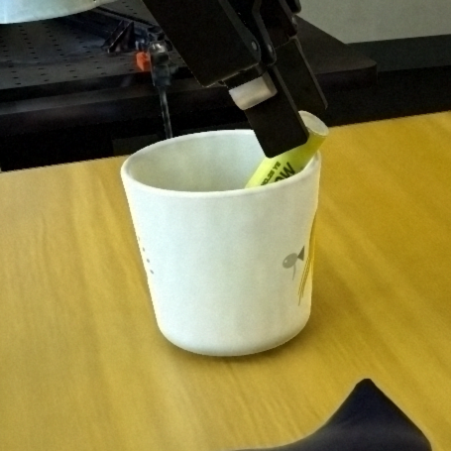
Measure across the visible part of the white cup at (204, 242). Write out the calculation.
Physical size: about 8.4 cm
Edge pixels: (138, 242), (314, 242)
Apparent size = 314 - 138 = 176 px
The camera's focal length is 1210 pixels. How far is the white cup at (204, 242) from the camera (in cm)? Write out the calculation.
Depth = focal length * physical size / apparent size = 1210 * 8.4 / 176 = 57.8 cm
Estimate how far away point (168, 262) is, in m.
0.56
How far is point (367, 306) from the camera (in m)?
0.63
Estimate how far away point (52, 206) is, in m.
0.79
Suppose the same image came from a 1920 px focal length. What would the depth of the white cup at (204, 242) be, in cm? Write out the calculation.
Depth = focal length * physical size / apparent size = 1920 * 8.4 / 176 = 91.6 cm
